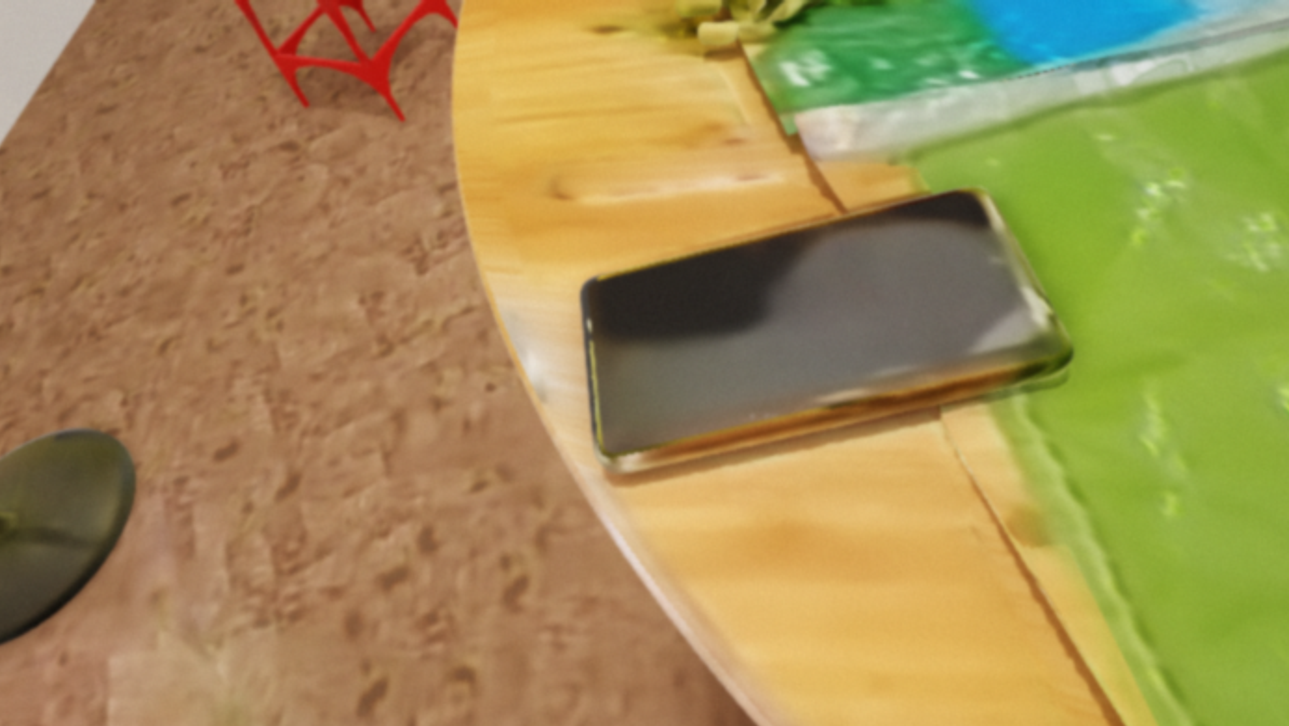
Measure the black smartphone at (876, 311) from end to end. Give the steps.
Physical span: about 15.6 cm
Edges: (586, 376), (1035, 276)
Span in pixels = sqrt((1035 - 586)^2 + (376 - 276)^2) = 460 px
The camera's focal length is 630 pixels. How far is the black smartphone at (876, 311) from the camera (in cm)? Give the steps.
Distance from the camera = focal length * physical span / span in pixels = 630 * 15.6 / 460 = 21.4 cm
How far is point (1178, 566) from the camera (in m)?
0.172
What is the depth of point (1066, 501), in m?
0.183
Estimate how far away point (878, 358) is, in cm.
20.6
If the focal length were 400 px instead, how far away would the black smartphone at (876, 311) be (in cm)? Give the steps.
Distance from the camera = focal length * physical span / span in pixels = 400 * 15.6 / 460 = 13.6 cm
